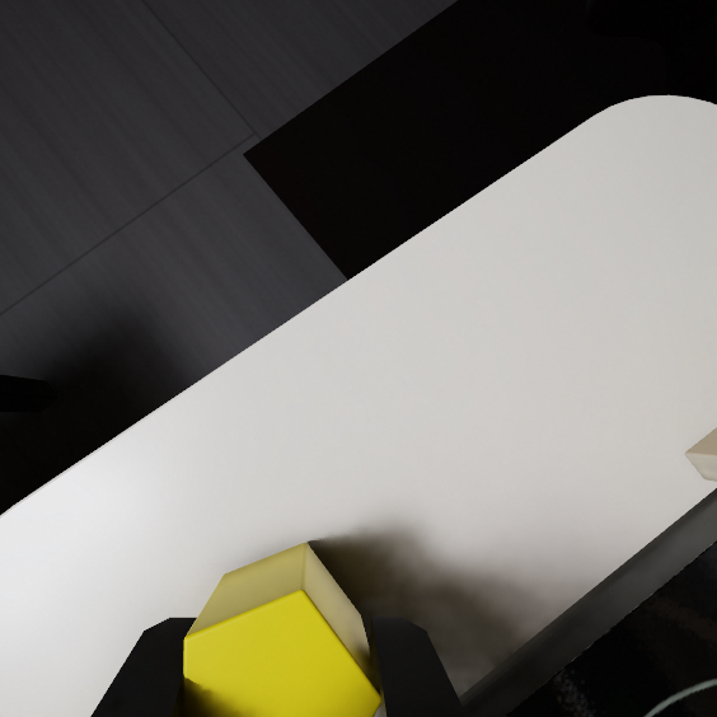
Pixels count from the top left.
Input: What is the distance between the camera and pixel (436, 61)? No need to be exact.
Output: 78 cm.
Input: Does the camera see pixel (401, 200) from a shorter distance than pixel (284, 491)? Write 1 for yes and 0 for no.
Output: 0
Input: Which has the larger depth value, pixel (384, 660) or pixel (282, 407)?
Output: Pixel (282, 407).
